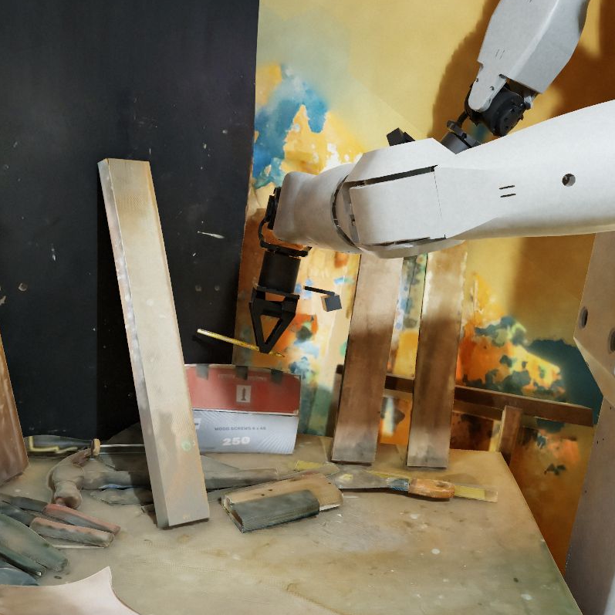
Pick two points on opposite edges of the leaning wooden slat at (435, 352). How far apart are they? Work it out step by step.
Physical size ≈ 6.8 cm
Edges: (416, 351), (458, 354)
Apparent size = √((458 − 416)² + (354 − 351)²) = 42 px
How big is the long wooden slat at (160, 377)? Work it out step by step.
Physical size ≈ 49.1 cm
Edges: (124, 159), (184, 523)
Apparent size = √((184 − 124)² + (523 − 159)²) = 369 px
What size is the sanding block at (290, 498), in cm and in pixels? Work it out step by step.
Physical size ≈ 15.8 cm
Edges: (227, 514), (337, 487)
Apparent size = √((337 − 227)² + (514 − 487)²) = 113 px
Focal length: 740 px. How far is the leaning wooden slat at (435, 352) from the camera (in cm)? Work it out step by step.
Depth = focal length × physical size / apparent size = 740 × 6.8 / 42 = 119.8 cm
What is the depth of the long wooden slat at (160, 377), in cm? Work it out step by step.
Depth = focal length × physical size / apparent size = 740 × 49.1 / 369 = 98.5 cm
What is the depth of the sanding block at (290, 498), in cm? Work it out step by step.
Depth = focal length × physical size / apparent size = 740 × 15.8 / 113 = 103.5 cm
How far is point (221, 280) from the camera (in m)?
1.162
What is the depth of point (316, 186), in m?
0.860
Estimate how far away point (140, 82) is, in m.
0.999
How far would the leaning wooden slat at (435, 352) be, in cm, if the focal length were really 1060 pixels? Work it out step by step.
Depth = focal length × physical size / apparent size = 1060 × 6.8 / 42 = 171.6 cm
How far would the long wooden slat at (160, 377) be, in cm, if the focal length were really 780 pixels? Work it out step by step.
Depth = focal length × physical size / apparent size = 780 × 49.1 / 369 = 103.8 cm
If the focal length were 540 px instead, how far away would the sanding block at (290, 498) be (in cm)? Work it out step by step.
Depth = focal length × physical size / apparent size = 540 × 15.8 / 113 = 75.5 cm
